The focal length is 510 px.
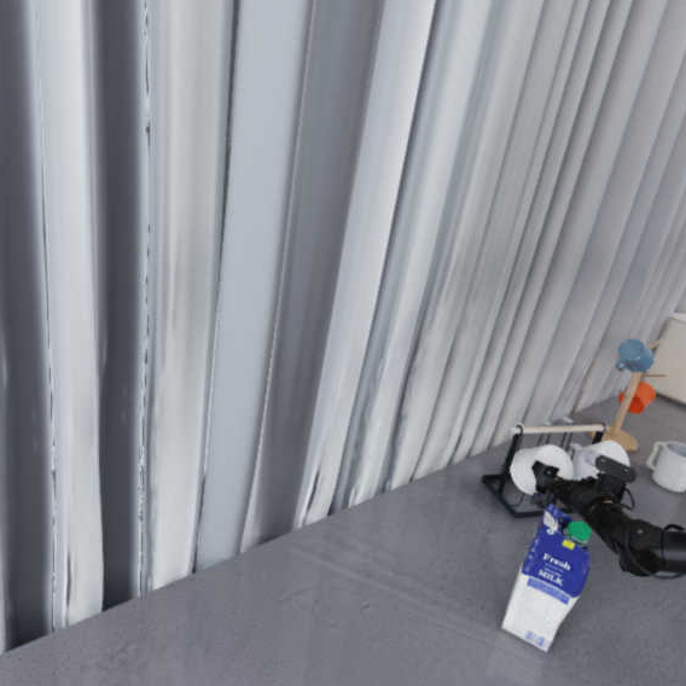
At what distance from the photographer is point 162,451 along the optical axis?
0.673 metres

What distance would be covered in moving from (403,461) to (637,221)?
2.874ft

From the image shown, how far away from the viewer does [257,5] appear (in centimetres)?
56.1

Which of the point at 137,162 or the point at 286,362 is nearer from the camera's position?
the point at 137,162

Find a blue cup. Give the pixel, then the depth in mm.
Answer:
[635, 359], 1309 mm

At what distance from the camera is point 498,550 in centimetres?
94.9

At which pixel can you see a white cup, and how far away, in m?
(682, 463), 1.220 m

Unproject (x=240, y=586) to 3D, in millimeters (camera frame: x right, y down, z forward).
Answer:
(-156, 373, 778)

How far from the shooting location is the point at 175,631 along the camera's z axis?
69.1 cm

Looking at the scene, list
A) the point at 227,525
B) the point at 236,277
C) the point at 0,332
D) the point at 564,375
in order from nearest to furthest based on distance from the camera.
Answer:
the point at 0,332, the point at 236,277, the point at 227,525, the point at 564,375

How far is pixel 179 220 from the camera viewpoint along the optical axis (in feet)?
1.826

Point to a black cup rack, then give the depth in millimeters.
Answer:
(521, 515), 1047 millimeters

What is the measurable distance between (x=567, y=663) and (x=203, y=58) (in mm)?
907

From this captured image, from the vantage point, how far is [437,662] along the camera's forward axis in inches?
27.98

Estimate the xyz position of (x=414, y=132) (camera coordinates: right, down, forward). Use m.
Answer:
(0.110, -0.324, 0.793)

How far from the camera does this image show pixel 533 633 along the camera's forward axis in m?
0.759

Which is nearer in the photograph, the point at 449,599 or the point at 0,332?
the point at 0,332

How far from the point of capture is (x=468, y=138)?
0.856 metres

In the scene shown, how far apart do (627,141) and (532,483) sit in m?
0.798

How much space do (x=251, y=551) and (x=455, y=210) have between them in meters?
0.673
